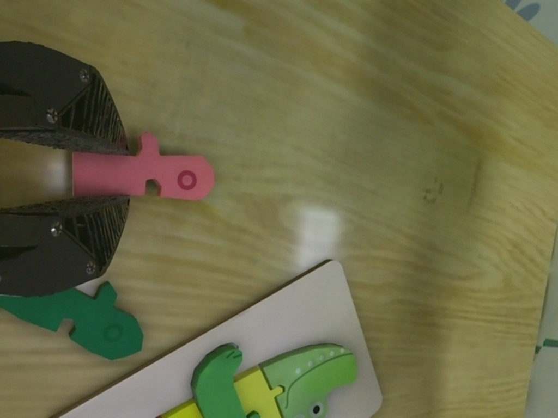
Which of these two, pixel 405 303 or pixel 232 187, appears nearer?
pixel 232 187

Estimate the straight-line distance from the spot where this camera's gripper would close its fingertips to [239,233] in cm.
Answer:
8.4

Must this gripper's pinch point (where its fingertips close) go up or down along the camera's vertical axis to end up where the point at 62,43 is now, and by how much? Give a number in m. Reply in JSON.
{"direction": "up", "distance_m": 0.064}

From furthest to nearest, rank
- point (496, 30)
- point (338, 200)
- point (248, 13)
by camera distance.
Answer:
point (496, 30)
point (338, 200)
point (248, 13)

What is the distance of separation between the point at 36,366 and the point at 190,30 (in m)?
0.19

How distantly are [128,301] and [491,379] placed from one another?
0.35 metres

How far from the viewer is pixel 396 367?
0.33 m

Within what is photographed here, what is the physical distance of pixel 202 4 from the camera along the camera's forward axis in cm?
23.6

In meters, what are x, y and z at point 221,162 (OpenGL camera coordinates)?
(-0.034, 0.028, -0.248)

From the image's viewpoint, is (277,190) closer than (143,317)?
No

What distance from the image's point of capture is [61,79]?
0.13 m

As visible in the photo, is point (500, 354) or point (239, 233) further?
point (500, 354)

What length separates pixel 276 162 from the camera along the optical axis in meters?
0.27

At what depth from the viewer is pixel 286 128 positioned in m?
0.27

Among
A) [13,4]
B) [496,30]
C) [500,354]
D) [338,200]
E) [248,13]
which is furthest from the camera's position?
[500,354]

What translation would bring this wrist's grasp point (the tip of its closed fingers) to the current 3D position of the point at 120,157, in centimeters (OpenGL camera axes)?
(0.2, 0.8, 0.5)

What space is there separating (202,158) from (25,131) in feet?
0.31

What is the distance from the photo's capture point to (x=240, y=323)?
253 mm

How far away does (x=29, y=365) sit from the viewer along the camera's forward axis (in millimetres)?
203

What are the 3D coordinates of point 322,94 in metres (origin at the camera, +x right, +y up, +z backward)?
(0.029, 0.077, -0.282)

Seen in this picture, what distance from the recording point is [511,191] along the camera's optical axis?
401mm

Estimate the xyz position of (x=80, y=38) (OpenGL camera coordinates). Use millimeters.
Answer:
(-98, 84, -206)

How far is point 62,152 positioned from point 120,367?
11.7 cm

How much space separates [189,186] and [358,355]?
182 millimetres

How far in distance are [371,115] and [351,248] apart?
0.10 m

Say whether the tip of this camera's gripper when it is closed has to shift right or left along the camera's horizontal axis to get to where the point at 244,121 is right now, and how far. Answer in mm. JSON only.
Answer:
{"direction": "right", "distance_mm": 54}

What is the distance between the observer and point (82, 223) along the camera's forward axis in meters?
0.14
